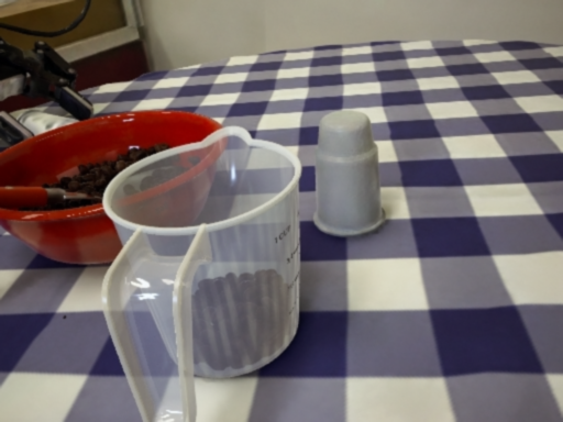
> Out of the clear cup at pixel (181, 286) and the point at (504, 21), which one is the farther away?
The point at (504, 21).
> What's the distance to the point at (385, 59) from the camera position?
About 67 centimeters.
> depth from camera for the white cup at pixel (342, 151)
About 30 centimeters.
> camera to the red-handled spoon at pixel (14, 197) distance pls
About 29 centimeters.
